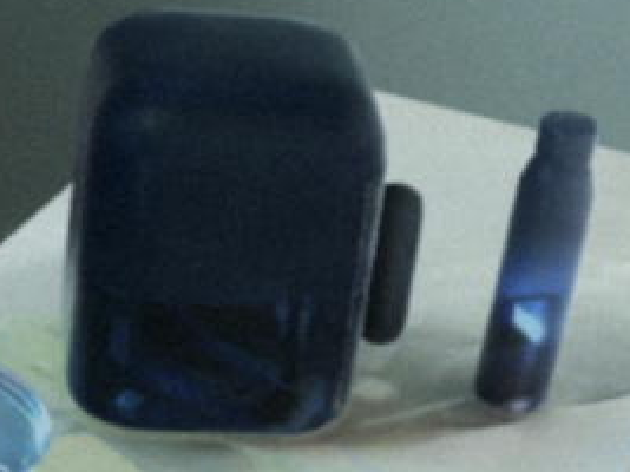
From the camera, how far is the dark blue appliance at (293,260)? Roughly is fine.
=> The dark blue appliance at (293,260) sits about 2.0m away.
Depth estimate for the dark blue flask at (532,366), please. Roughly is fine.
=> Estimated at 2.1m.
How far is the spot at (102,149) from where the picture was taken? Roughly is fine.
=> Maybe 1.9m.
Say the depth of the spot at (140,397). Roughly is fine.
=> Depth: 2.0m.
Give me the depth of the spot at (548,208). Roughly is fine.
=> I'd say 2.1m.
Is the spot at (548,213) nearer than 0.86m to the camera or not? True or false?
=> False.
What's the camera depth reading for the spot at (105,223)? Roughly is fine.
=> Somewhere near 2.0m.
